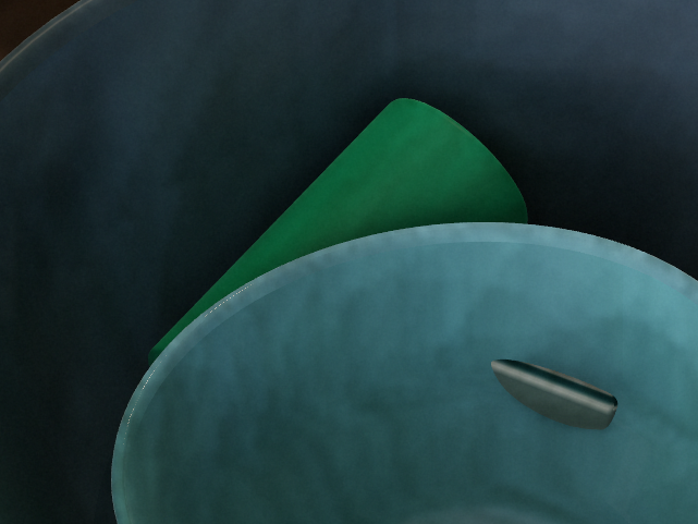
### Could you estimate how far the spot at (x=284, y=64) is from the camera? Say it as you would aloud.
Four hundred sixty-four millimetres

### i need the depth for the spot at (x=660, y=366)
Say it as you would aloud.
Four hundred fifteen millimetres

### Between the spot at (x=235, y=75) and the spot at (x=284, y=64), how far is it? Say it as you would aloud.
Nine millimetres

### Is the spot at (x=54, y=350) less than 1000 millimetres out from the lens? (Y/N)
Y

### what is distance between the spot at (x=77, y=126) and the spot at (x=660, y=366)
Say it as you would aloud.
Ninety-nine millimetres

### camera to the spot at (x=235, y=75) distance pls
Say it as you would aloud.
Four hundred sixty millimetres

### Kindly provide the distance between the spot at (x=354, y=98) and the spot at (x=54, y=350). Say it as you would aloud.
Sixty-nine millimetres

### In this picture, how far from the camera is the spot at (x=77, y=126)? Say it as you would aloud.
Four hundred forty-two millimetres

